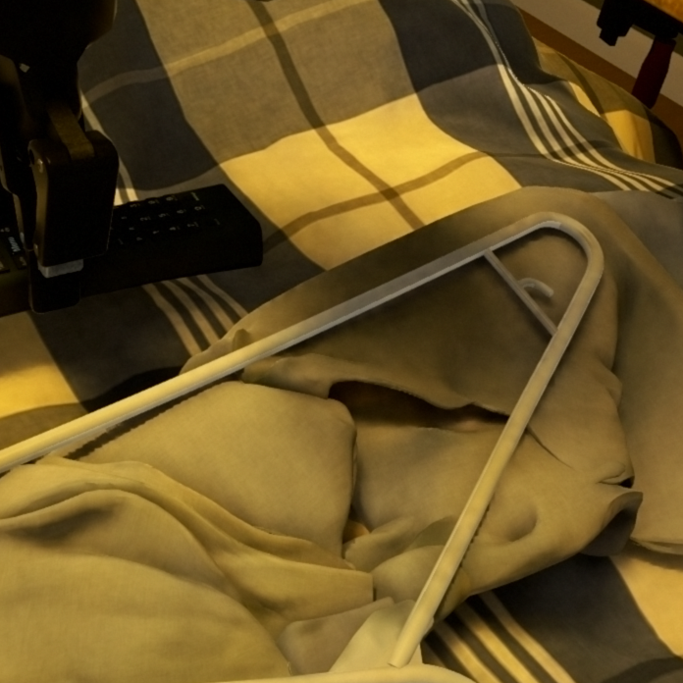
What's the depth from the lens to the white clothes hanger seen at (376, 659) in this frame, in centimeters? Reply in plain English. The depth at the white clothes hanger seen at (376, 659) is 31.8 cm.
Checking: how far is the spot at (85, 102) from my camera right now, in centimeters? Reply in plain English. The distance between the lens and the spot at (85, 102) is 59.6 cm.
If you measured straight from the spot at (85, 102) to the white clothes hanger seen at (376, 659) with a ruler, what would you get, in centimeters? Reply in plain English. The straight-line distance between the spot at (85, 102) and the white clothes hanger seen at (376, 659) is 41.6 cm.
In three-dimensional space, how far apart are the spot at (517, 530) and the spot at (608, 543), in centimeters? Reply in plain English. The distance of the spot at (517, 530) from the spot at (608, 543) is about 5.7 cm.
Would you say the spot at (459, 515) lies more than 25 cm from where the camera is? yep
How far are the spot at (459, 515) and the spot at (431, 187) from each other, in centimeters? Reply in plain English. The vector from the spot at (459, 515) to the spot at (431, 187) has a length of 28.4 cm.
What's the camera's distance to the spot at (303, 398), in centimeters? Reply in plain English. In camera coordinates, the spot at (303, 398) has a depth of 35.6 cm.
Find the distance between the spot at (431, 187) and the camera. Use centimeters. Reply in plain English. Along the camera's viewing axis, the spot at (431, 187) is 59.5 cm out.
